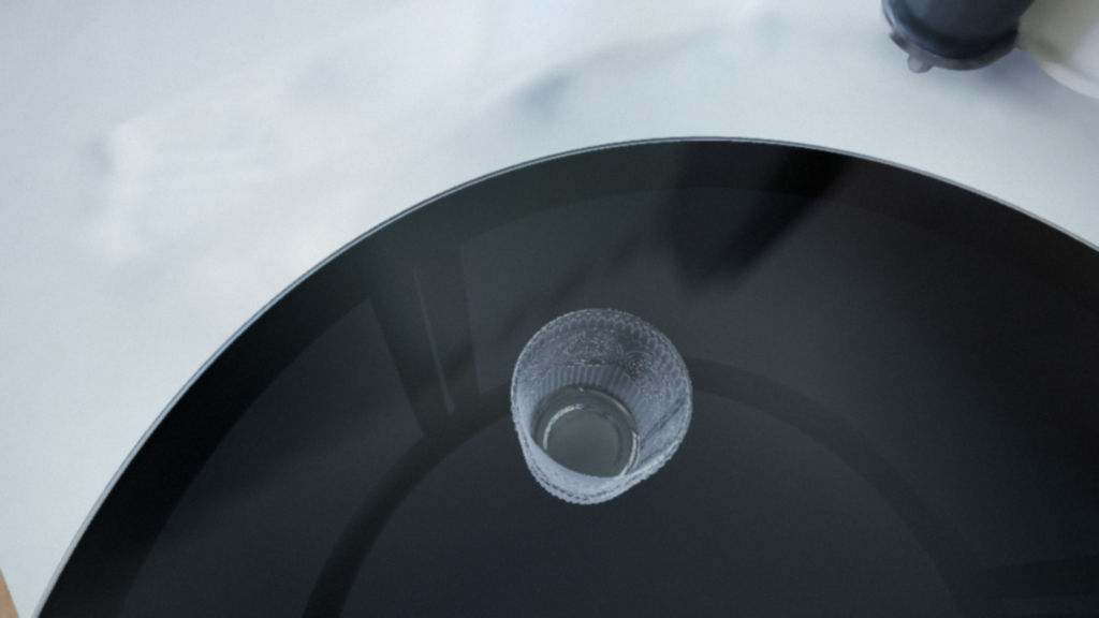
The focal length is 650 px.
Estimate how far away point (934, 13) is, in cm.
101.2
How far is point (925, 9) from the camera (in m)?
1.019
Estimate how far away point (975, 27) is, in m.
0.997
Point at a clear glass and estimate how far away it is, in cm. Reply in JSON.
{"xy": [618, 388], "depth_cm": 35.7}
